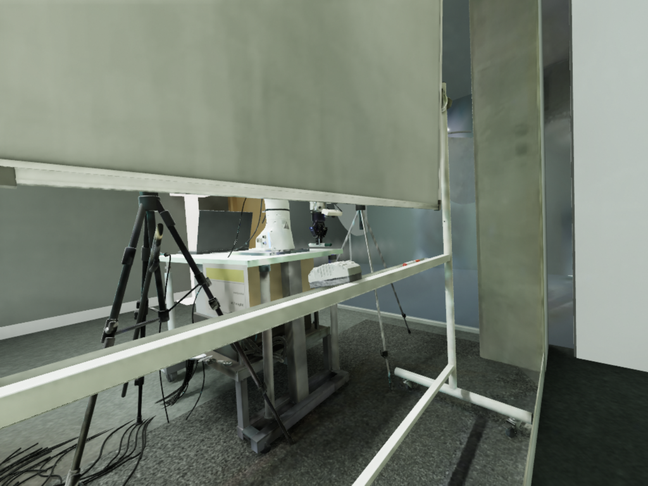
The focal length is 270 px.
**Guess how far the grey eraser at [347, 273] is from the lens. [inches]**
~25.0 inches

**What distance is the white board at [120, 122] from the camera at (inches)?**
~12.4 inches

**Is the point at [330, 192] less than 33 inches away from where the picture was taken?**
yes

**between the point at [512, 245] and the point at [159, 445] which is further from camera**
the point at [512, 245]

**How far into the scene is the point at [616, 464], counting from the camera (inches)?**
~34.8 inches

